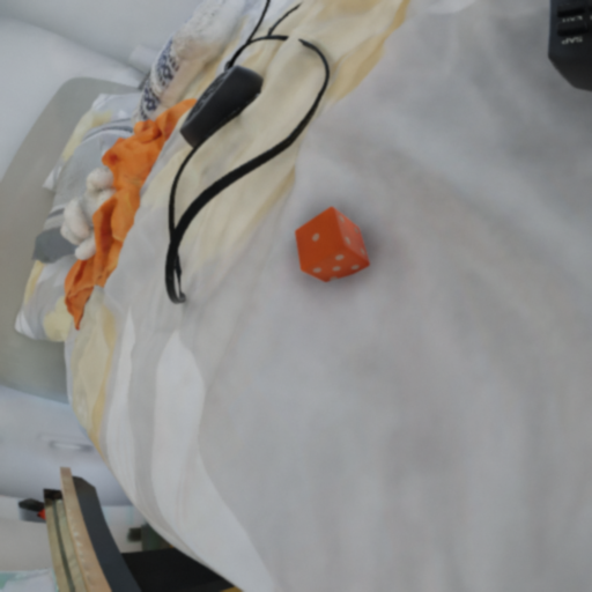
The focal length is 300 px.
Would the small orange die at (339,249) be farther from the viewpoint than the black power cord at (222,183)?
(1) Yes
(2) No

2

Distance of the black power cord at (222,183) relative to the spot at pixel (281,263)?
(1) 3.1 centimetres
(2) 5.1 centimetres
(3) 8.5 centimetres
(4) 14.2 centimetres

2

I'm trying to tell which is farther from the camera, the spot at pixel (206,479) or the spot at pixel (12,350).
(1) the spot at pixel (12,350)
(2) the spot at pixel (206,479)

1

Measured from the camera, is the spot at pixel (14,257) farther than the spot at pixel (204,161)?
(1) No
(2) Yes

2

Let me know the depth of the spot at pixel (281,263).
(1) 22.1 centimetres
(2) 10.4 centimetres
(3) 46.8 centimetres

2

